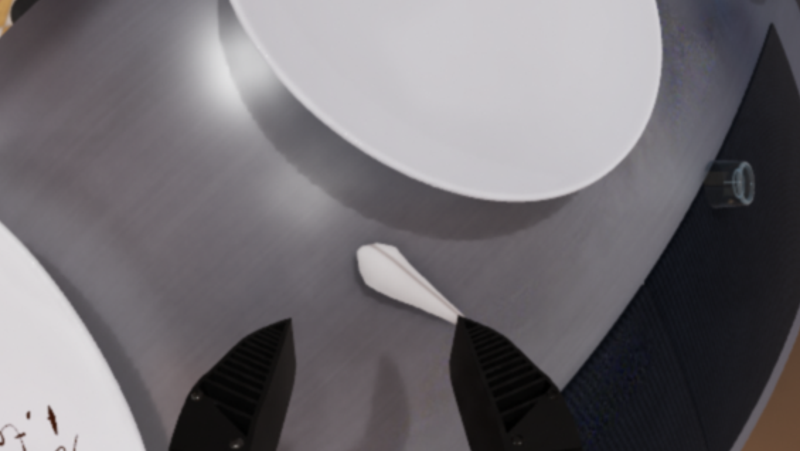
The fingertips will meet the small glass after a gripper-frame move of 0.350 m right, 0.007 m up and 0.175 m forward.
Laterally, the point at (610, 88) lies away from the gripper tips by 0.171 m right.
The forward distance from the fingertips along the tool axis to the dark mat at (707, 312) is 0.152 m.
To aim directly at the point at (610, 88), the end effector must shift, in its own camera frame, up.
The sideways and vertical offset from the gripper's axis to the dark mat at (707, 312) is 0.364 m right and 0.125 m down.
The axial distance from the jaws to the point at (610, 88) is 0.151 m.
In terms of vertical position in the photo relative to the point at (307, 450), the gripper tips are further up.
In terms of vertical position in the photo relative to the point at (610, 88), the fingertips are further down.
